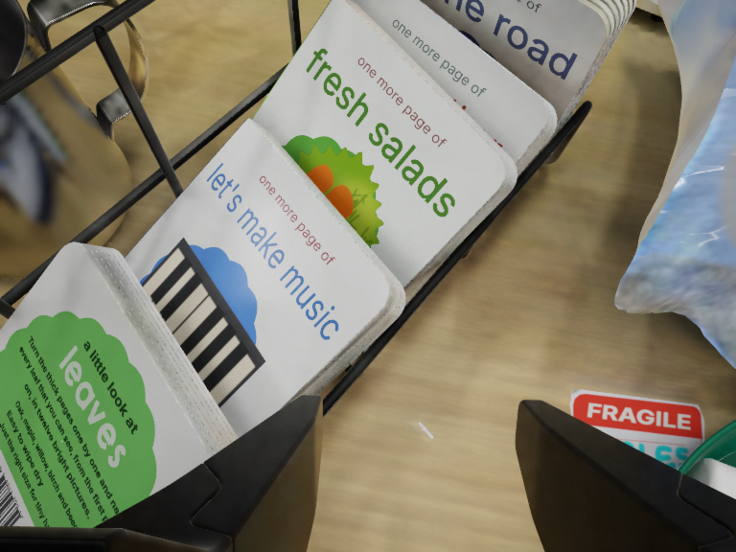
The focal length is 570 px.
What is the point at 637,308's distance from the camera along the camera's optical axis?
7.28 inches

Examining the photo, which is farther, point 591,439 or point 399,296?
point 399,296

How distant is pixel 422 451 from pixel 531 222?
0.11 metres

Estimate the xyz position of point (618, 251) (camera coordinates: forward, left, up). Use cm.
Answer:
(25.3, -11.1, 1.1)

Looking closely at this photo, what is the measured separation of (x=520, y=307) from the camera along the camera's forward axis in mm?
240

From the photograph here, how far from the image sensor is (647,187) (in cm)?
26.7

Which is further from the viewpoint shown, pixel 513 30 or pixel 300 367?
pixel 513 30

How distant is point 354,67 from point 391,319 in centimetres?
8.6

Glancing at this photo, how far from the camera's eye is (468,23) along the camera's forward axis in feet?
0.66

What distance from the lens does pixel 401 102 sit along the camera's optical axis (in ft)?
0.60

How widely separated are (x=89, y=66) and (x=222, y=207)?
0.454 feet

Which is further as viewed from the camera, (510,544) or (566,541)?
(510,544)

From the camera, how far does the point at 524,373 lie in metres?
0.23

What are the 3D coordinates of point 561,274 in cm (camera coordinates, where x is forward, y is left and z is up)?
(24.7, -8.3, 0.1)

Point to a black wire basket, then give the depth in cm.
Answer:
[106,22], 14.4 cm

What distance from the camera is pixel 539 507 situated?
9.5cm

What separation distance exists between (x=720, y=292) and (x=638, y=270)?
0.114ft

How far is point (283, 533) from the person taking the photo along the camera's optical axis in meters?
0.08
